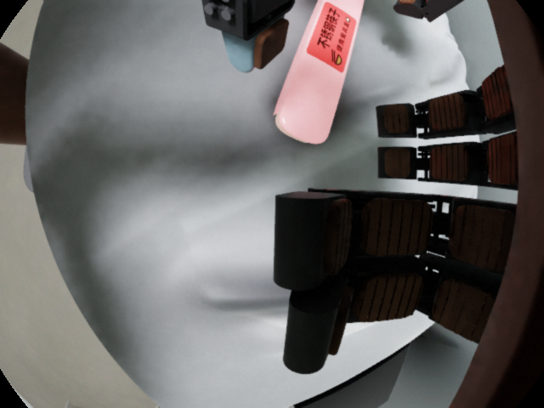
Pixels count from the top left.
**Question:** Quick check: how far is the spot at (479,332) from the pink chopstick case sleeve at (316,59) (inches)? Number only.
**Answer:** 7.2

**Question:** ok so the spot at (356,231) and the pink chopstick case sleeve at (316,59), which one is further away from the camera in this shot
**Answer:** pink chopstick case sleeve at (316,59)

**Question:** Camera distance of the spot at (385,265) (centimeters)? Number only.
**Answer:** 6.5

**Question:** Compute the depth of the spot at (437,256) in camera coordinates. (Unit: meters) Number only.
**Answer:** 0.072

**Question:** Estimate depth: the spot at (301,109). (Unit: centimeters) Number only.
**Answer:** 14.3

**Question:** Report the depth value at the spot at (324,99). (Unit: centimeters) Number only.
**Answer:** 14.7

